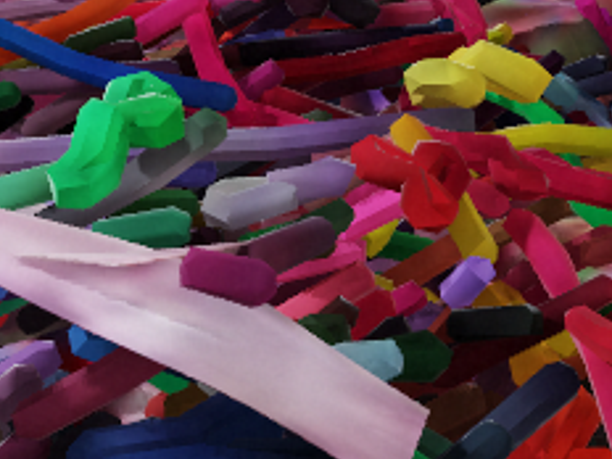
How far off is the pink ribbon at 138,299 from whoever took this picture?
8.3 inches.

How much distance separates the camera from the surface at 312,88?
15.7 inches.

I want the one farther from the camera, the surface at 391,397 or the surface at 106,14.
The surface at 106,14.

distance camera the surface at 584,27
19.4 inches.

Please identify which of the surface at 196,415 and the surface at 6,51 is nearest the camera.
The surface at 196,415.

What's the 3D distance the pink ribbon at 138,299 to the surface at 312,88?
7.7 inches.

